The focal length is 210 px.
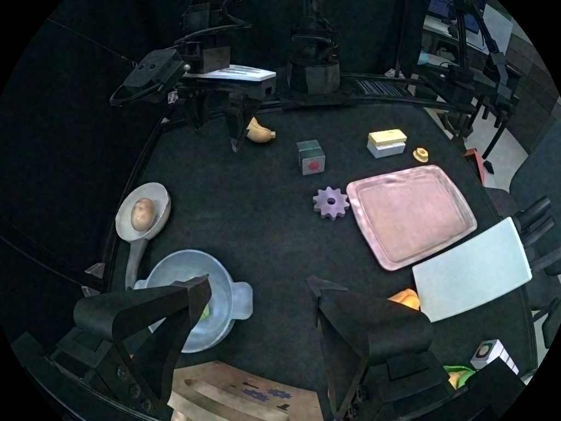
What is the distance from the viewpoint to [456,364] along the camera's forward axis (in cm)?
14.9

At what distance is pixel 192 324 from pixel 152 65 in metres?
0.194

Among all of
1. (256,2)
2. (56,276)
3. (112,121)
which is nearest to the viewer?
(56,276)

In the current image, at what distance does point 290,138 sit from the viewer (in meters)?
0.396

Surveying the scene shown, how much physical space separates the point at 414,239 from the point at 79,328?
34.0 cm

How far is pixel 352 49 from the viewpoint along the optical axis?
511 mm

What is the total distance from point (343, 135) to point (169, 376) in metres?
0.436

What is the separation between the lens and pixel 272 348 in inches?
8.04

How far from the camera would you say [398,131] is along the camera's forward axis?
340mm

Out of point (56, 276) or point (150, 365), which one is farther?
point (56, 276)

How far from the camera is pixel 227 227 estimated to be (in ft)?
0.980

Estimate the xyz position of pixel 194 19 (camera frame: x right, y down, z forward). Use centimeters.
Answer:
(-8.6, -19.0, 13.3)

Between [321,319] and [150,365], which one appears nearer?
[150,365]

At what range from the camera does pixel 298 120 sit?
43.1 cm

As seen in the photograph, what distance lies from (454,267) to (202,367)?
10.98 inches

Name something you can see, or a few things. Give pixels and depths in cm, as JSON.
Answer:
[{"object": "toy gear", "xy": [327, 210], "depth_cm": 28.8}, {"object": "pink rectangular slab", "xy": [402, 219], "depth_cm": 27.6}, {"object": "green block", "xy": [313, 157], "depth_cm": 31.0}]

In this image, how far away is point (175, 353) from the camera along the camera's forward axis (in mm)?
71

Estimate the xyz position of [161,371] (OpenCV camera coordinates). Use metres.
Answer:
(-0.049, 0.066, 0.057)
